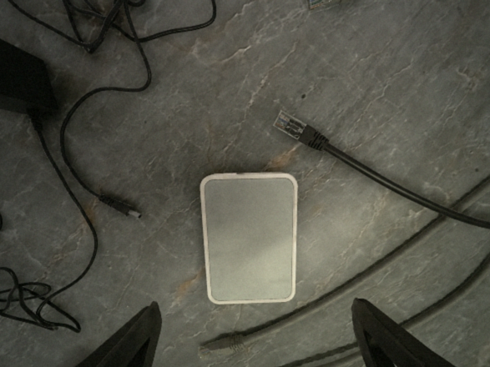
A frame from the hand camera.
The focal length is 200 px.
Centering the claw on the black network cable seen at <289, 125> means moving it 0.03 meters right and 0.08 meters up.
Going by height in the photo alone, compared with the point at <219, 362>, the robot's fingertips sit higher.
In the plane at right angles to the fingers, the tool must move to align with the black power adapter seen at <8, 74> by 0.15 meters left and 0.11 meters up.
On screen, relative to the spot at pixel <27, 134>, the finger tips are lower.
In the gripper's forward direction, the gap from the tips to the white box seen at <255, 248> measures 0.06 meters.
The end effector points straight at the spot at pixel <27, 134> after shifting 0.17 meters left and 0.07 meters up.
